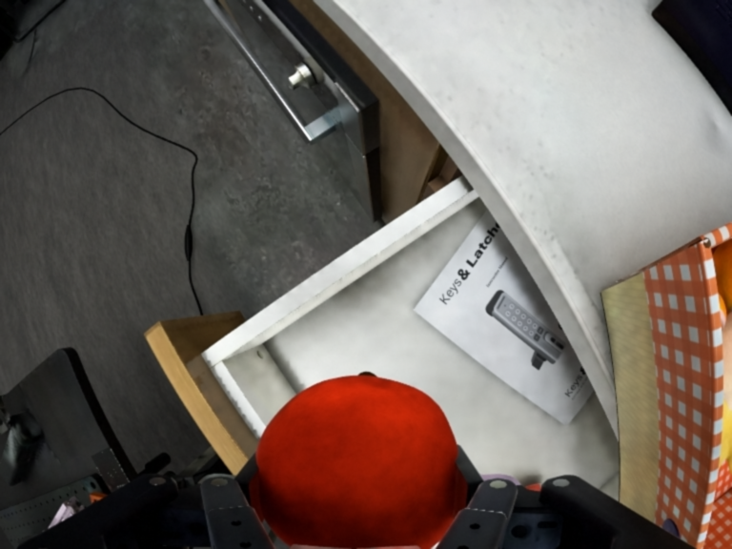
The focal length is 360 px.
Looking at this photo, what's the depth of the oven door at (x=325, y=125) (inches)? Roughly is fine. 19 in
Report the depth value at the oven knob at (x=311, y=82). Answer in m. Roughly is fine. 0.39 m
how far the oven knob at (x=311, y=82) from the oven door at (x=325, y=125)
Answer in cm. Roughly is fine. 10 cm
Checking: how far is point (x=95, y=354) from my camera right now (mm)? 1104 mm
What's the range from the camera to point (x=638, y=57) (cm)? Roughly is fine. 18 cm
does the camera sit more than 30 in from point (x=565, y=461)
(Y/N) N
